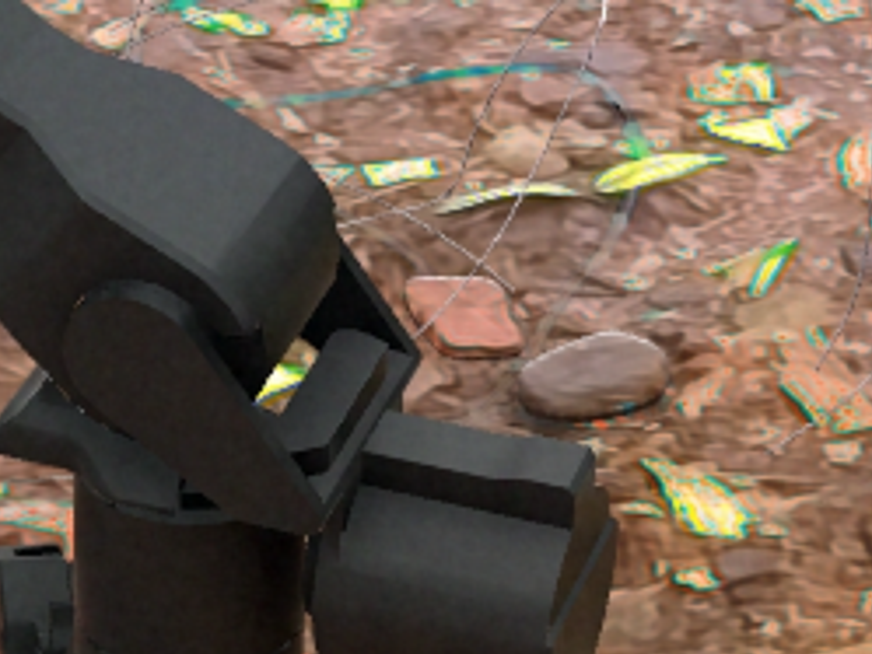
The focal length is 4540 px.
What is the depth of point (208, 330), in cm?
104.7
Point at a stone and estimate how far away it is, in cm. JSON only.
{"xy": [604, 393], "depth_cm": 154.3}
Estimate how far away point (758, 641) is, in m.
1.444
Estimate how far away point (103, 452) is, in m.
1.089
